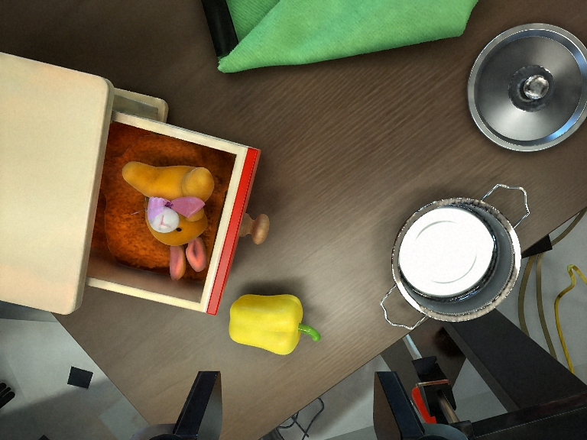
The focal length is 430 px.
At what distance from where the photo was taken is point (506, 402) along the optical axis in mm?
524

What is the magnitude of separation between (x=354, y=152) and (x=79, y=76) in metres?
0.207

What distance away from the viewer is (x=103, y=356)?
0.394 meters

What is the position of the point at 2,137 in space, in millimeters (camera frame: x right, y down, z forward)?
(-172, -49, 254)

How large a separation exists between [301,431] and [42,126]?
1134 mm

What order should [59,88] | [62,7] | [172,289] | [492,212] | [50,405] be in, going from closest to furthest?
[59,88]
[172,289]
[492,212]
[62,7]
[50,405]

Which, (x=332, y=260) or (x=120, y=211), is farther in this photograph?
(x=332, y=260)

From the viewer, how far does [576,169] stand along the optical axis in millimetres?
349

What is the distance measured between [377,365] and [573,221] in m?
0.606

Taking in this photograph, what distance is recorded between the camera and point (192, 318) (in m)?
0.384

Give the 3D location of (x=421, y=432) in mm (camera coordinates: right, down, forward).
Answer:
(35, 57, 116)

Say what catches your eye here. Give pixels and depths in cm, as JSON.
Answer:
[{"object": "silver pot lid", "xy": [547, 105], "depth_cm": 33.9}, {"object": "yellow bell pepper", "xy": [263, 320], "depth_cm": 33.8}, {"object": "orange toy", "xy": [186, 184], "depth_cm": 26.9}]

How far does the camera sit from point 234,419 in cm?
39.6

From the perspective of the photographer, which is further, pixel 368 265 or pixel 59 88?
pixel 368 265

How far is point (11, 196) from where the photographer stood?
0.260 m

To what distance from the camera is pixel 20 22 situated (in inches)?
13.97

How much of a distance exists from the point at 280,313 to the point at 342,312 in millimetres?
67

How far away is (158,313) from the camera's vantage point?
1.263 feet
